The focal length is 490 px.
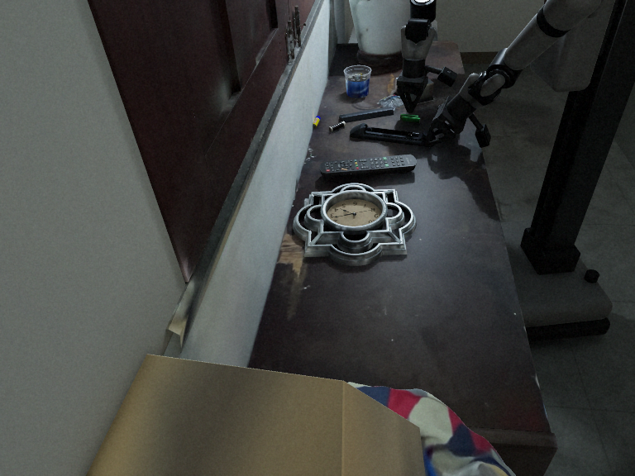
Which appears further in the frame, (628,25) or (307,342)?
(628,25)

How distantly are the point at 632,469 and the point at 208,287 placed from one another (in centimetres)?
137.3

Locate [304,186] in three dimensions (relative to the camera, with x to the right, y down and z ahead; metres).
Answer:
(-0.030, -0.119, 1.122)

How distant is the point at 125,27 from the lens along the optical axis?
378 millimetres

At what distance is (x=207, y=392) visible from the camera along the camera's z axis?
15.53 inches

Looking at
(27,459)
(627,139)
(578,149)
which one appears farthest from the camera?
(627,139)

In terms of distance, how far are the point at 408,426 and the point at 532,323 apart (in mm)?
1174

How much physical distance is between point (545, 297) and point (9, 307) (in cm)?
159.0

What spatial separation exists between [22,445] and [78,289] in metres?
0.100

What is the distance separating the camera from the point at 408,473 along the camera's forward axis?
0.474 m

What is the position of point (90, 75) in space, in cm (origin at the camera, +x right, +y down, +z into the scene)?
(-15.9, -11.4, 34.2)

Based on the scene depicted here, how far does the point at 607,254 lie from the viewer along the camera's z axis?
1967mm

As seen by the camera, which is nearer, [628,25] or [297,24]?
[297,24]

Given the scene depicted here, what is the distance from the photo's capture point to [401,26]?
5.070 ft

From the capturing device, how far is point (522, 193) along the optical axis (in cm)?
230.8

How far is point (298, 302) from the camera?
0.852 m

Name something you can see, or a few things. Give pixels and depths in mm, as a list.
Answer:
- silver wall clock (354, 205): 1018 mm
- plastic cup (359, 82): 1419 mm
- black battery cover (364, 116): 1348 mm

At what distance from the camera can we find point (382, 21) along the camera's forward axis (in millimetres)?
1522
